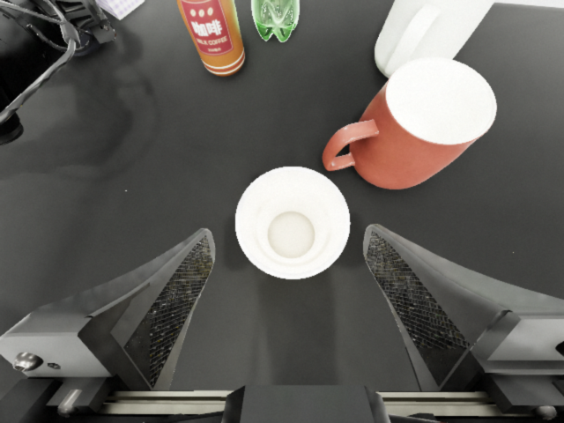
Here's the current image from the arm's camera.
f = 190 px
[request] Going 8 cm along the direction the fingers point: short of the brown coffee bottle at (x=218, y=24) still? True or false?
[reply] True
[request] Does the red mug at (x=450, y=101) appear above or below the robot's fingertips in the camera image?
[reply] Above
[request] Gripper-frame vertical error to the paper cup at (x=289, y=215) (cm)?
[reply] Down: 3.0 cm
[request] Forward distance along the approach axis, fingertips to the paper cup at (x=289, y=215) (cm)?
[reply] 8.4 cm
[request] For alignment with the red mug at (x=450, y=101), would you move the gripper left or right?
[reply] Right
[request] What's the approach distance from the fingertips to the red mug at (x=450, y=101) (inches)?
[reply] 4.2 in
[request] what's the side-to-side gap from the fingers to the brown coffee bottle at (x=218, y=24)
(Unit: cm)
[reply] Left: 7.4 cm
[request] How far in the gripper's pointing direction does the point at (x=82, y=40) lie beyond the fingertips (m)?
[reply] 0.242 m
